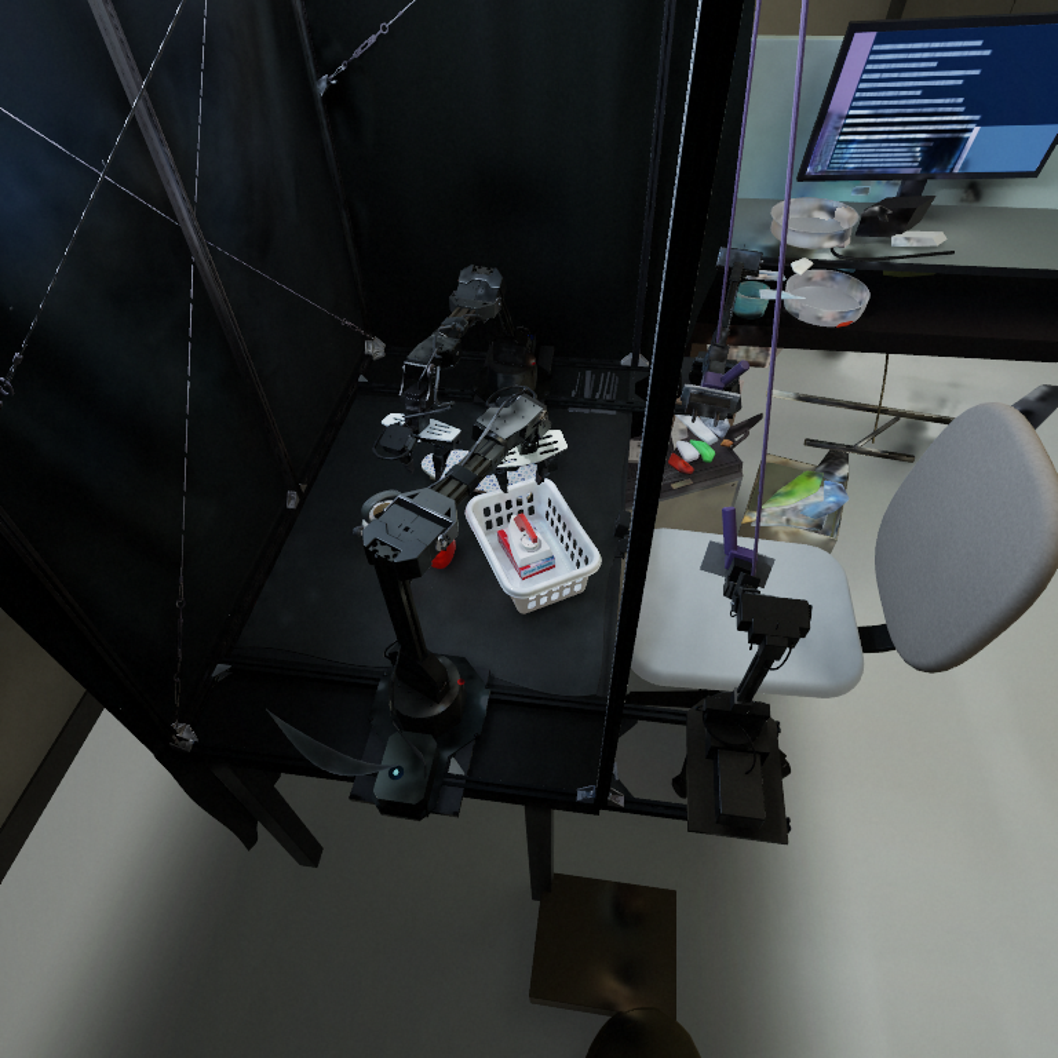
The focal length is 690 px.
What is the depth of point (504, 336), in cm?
168.6
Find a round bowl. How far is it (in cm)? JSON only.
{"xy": [810, 218], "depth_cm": 200.6}
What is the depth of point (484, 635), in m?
1.351
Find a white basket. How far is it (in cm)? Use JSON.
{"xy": [569, 579], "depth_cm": 130.3}
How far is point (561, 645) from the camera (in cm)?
133.2
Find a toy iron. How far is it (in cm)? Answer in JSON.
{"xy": [531, 548], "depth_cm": 140.9}
